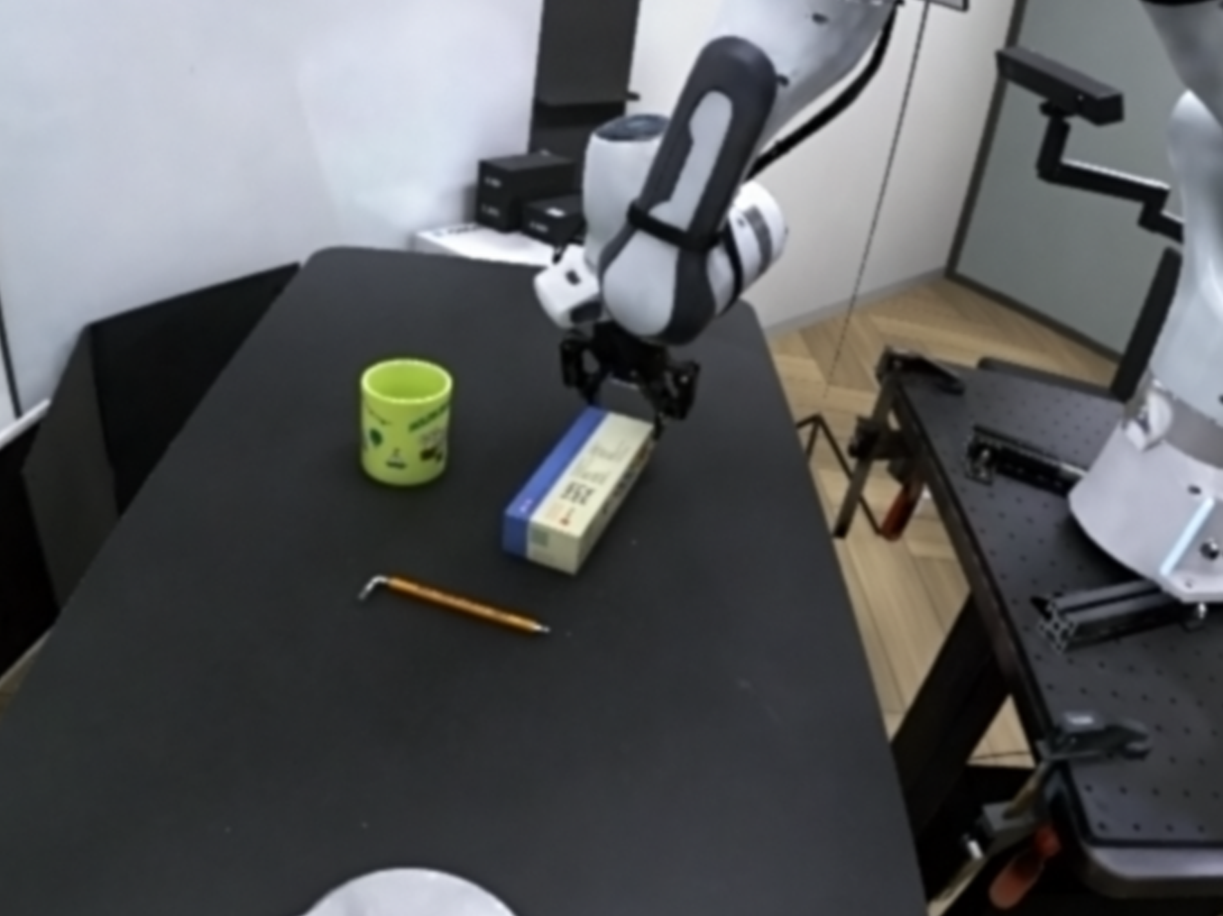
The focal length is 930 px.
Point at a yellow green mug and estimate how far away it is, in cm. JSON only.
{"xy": [389, 416], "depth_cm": 85.3}
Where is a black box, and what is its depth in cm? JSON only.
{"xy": [544, 180], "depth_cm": 180.1}
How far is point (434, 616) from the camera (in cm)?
76.6
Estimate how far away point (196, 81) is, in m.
1.317
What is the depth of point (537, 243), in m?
1.787
